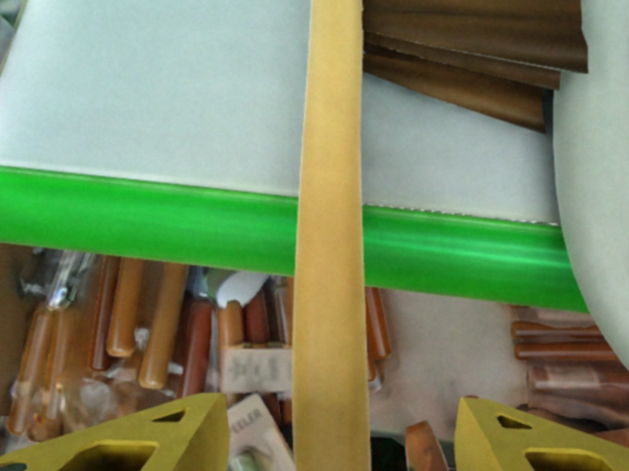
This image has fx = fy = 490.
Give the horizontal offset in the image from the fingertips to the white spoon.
left: 10.0 cm
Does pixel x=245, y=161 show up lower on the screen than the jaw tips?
no
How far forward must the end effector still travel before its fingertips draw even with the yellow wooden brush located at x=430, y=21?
9.0 cm
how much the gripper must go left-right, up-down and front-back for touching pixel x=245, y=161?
left: 3.5 cm, up: 2.2 cm and forward: 8.9 cm
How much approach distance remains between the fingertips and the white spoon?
32.0 cm
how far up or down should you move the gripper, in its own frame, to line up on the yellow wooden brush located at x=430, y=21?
up: 6.6 cm
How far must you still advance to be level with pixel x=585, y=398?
27.6 cm
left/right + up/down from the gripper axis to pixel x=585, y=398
right: 22.2 cm and down: 25.6 cm
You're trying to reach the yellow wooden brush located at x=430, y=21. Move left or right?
right
